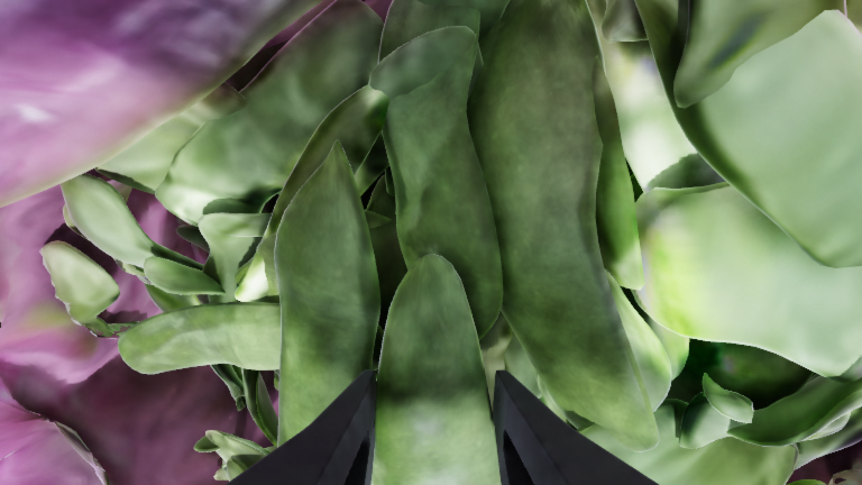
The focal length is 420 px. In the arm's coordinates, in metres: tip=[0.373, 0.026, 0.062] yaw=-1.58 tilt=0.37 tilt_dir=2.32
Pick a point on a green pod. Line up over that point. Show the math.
Green pod: at (547, 95)
Going straight down, the gripper lands at: (450, 340)
Gap right in the picture ~ 0.015 m
Gap up in the picture ~ 0.069 m
Picture right, in the arm's axes = (cos(yaw), sin(yaw)) = (cos(-1.58), sin(-1.58)) = (-0.009, -1.000)
Picture up, in the arm's axes = (-sin(yaw), cos(yaw)) = (1.000, -0.009)
Move = gap right * picture right + gap up * picture up = 0.015 * (-0.009, -1.000) + 0.069 * (1.000, -0.009) = (0.069, -0.016) m
Target = tip + move = (0.373, 0.026) + (0.069, -0.016) = (0.442, 0.010) m
Distance to move = sqrt(0.069**2 + (-0.016)**2) = 0.071 m
Lined up already (within 0.02 m)? 0.071 >= 0.02, so no
